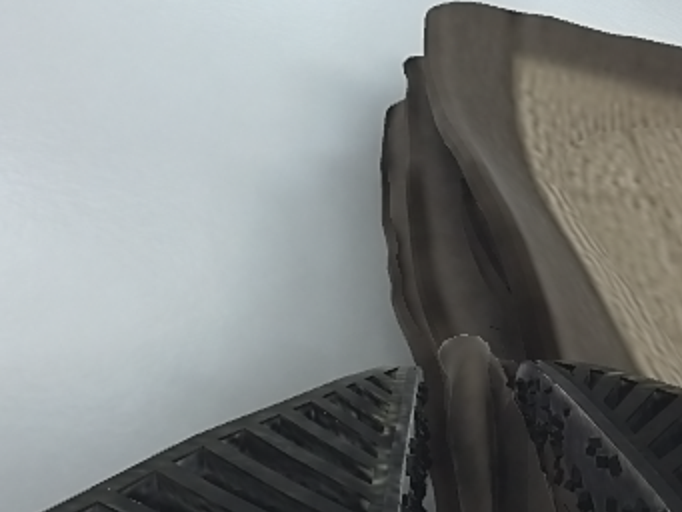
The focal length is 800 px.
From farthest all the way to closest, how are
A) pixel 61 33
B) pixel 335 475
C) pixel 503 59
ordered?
pixel 61 33
pixel 503 59
pixel 335 475

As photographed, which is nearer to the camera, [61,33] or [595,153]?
[595,153]

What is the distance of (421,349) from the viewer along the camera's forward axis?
9.9 centimetres

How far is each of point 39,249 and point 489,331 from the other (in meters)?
0.070

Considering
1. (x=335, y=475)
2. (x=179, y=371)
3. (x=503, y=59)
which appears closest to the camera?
(x=335, y=475)

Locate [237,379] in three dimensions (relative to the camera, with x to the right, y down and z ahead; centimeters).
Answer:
(-1.5, 1.8, 11.7)

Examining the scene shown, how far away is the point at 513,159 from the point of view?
0.407 ft

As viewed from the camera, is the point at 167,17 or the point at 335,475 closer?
the point at 335,475

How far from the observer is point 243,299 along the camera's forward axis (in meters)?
0.127

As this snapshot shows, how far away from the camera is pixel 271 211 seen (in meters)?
0.142

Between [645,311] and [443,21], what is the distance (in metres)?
0.062

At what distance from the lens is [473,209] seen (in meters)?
0.122

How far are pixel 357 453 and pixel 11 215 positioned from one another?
0.294 feet

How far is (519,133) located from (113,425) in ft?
0.250

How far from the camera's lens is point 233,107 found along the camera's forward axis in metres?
0.160

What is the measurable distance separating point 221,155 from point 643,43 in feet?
0.263

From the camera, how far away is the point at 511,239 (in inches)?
3.72

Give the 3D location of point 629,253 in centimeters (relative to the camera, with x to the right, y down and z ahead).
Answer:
(4.3, 0.0, 11.7)

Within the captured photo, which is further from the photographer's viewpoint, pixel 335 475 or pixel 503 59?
pixel 503 59

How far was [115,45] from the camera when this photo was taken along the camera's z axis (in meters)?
0.165

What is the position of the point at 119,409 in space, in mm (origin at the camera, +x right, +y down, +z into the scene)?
(-29, 20, 109)

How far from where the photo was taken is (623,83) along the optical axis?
0.463ft

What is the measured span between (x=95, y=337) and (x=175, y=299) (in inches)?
0.53
